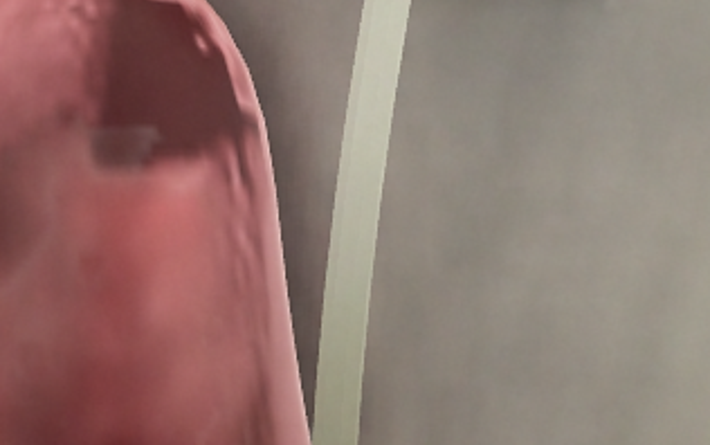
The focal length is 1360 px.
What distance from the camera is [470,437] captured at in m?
0.158

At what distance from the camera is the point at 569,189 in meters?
0.155

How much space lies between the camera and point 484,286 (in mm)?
156

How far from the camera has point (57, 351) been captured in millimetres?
120

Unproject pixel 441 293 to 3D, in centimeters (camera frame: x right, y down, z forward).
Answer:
(1.0, 0.8, 15.6)

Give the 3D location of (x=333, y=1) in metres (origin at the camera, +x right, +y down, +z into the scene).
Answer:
(-0.002, -0.025, 0.150)

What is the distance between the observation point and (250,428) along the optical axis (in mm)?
128

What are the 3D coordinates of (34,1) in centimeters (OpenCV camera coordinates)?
(-2.9, -2.0, 11.9)

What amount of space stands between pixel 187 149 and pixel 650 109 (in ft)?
0.191

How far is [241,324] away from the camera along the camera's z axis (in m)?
0.127

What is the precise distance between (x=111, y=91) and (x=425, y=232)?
0.049 m

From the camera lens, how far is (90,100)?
11.7cm

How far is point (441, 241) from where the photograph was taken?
0.155 meters

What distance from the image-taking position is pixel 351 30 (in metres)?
0.151
